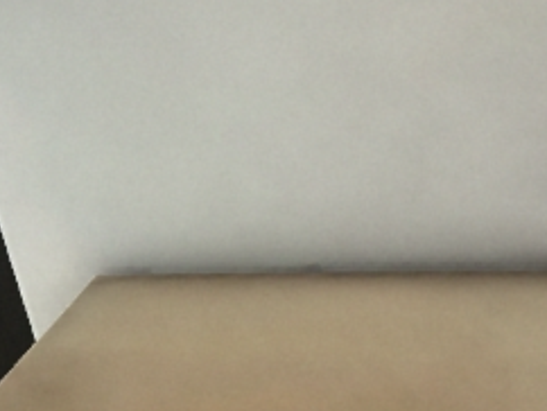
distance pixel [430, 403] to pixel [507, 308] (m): 0.036
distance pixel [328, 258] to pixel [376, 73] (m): 0.043
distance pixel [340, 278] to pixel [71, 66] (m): 0.072
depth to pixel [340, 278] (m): 0.157
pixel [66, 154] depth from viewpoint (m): 0.161
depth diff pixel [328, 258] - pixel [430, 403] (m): 0.048
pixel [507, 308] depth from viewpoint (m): 0.138
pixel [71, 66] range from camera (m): 0.154
